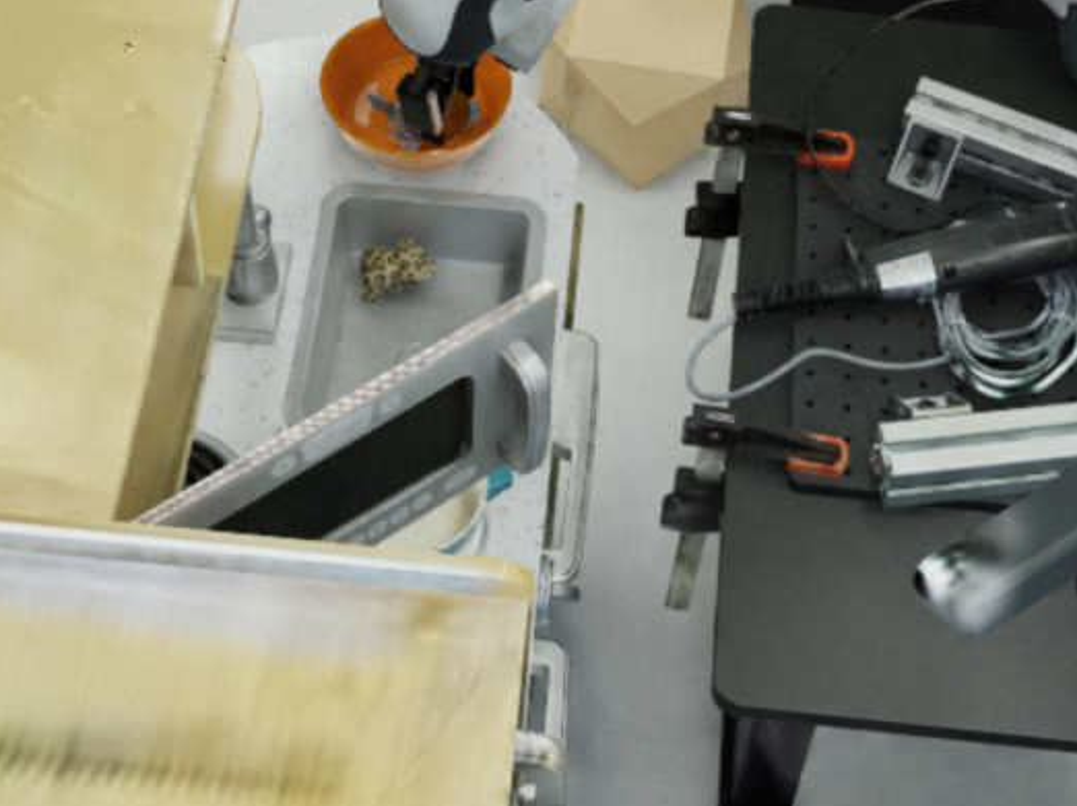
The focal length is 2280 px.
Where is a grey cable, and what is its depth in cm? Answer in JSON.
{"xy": [952, 328], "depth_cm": 153.7}
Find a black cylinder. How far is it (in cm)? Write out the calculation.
Position in the image: (1051, 233)
Edges: (908, 237), (919, 298)
Span in the image = sqrt((919 - 908)**2 + (298 - 237)**2) = 62 px
Real span ~ 4.3 cm
Distance = focal length * real span / span in the image = 2280 * 4.3 / 62 = 158.1 cm
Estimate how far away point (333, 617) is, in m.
1.147
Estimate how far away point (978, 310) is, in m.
1.581
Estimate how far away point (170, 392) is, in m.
1.464
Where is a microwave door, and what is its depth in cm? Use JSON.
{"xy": [388, 421], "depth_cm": 132.0}
